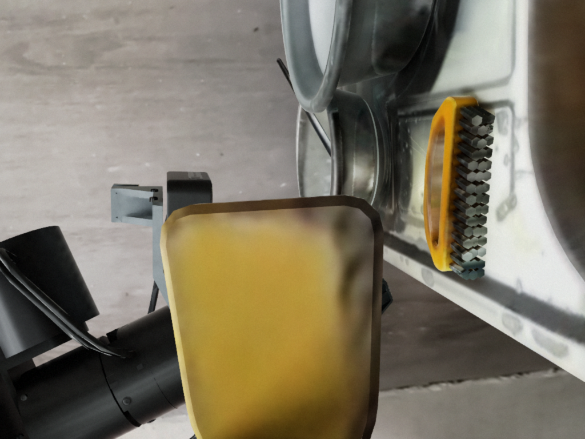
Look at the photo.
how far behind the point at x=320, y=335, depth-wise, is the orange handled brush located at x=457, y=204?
about 27.9 cm

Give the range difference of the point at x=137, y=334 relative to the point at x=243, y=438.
about 22.8 cm

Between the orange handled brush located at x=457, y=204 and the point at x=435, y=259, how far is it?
about 5.1 cm

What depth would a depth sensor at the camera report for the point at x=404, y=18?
about 40.1 cm

